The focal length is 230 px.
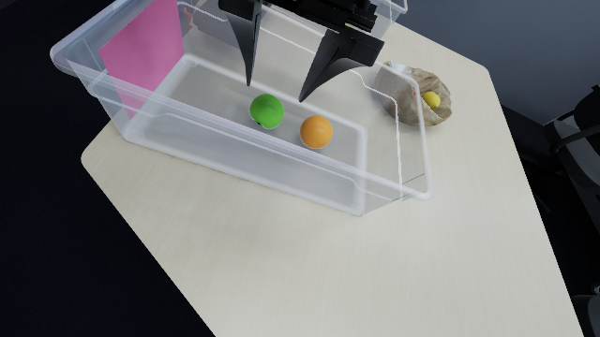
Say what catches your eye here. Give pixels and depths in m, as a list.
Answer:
- orange toy fruit [310, 132]: 0.286 m
- green toy apple [263, 109]: 0.271 m

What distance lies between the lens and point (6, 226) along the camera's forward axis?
27.97 inches

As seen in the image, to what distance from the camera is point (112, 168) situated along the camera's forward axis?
22.7 centimetres

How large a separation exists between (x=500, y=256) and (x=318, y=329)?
1.067 feet

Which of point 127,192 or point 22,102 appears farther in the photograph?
point 22,102

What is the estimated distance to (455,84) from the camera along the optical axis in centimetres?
57.9

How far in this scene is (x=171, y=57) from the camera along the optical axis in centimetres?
27.6

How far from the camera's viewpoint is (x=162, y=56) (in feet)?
0.85

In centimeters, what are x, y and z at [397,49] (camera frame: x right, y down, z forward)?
(24.4, -29.7, 56.0)

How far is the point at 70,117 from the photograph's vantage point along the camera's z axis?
917mm

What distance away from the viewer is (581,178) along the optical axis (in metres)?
1.22

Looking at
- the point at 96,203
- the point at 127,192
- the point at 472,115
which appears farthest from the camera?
the point at 96,203

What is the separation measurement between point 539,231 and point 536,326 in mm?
184

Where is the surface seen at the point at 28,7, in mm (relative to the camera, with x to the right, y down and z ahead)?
(-1217, -721, 1010)

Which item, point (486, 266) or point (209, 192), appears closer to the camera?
point (209, 192)

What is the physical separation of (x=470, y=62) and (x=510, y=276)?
628 mm

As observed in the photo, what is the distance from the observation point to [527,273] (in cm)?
35.8

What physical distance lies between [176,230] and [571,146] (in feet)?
6.64
